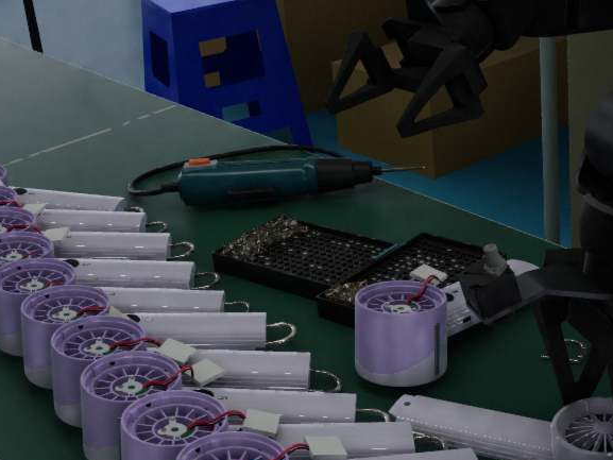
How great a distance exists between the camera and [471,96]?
1.093 meters

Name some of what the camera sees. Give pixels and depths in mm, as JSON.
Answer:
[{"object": "black mesh tray", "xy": [330, 248], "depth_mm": 1069}, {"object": "electric screwdriver", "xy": [203, 182], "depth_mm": 1195}]

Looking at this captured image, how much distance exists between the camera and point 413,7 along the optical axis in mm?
1129

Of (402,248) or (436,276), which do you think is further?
(402,248)

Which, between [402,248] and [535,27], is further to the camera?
[535,27]

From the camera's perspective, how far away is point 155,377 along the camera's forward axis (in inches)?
32.87

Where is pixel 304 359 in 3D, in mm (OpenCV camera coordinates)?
(-1, 88, 878)

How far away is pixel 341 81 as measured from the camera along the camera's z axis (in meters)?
1.157

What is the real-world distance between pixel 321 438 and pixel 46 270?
34.7 centimetres

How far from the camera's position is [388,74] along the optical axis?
3.910 ft

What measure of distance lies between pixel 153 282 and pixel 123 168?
34.2 centimetres

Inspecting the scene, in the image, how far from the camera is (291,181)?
119.1 centimetres

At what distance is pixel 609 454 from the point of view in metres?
0.731

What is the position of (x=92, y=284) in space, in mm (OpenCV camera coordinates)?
(-169, 43, 1026)

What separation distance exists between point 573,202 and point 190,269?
4.249 feet

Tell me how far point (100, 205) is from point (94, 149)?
24.2cm

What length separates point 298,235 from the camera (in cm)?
110.1
